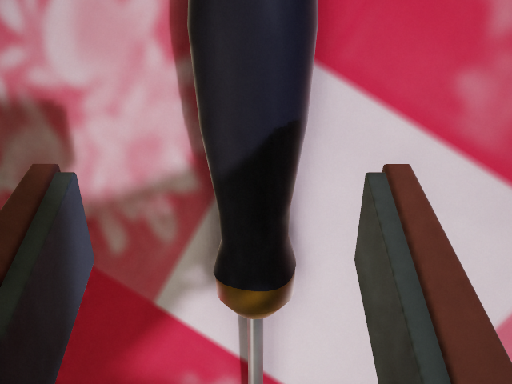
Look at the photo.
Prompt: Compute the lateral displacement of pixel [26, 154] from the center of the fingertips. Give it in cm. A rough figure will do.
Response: left 7

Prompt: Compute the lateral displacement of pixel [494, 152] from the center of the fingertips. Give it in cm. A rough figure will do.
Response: right 7

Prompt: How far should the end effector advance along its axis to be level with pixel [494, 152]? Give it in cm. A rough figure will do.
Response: 5

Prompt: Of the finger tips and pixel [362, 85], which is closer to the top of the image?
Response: pixel [362, 85]

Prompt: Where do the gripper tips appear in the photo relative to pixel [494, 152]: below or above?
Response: below

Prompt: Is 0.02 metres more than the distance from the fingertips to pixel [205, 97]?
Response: no

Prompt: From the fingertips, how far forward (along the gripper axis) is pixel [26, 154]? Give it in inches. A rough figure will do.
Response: 3

